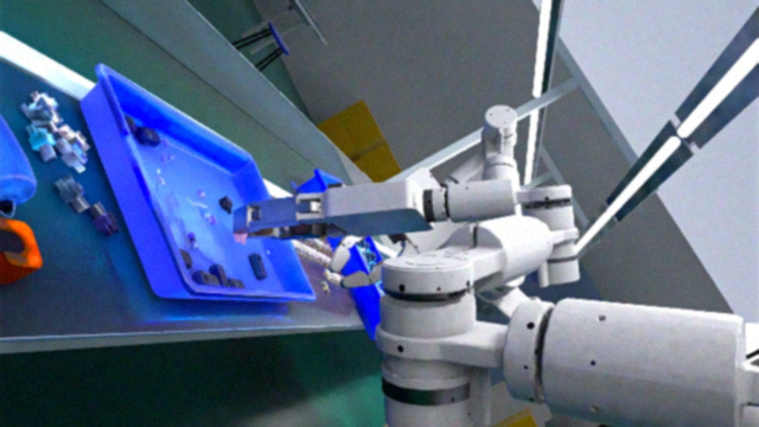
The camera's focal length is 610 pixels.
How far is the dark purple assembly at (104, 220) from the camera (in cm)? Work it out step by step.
Real span ≈ 3.2 cm
Edge pixels: (93, 204), (111, 231)
Span in the image = sqrt((111 - 93)^2 + (231 - 204)^2) = 32 px
Depth = focal length * real span / span in the image = 610 * 3.2 / 32 = 61.0 cm
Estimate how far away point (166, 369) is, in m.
2.03
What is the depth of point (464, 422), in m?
0.54
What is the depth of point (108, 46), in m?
0.89
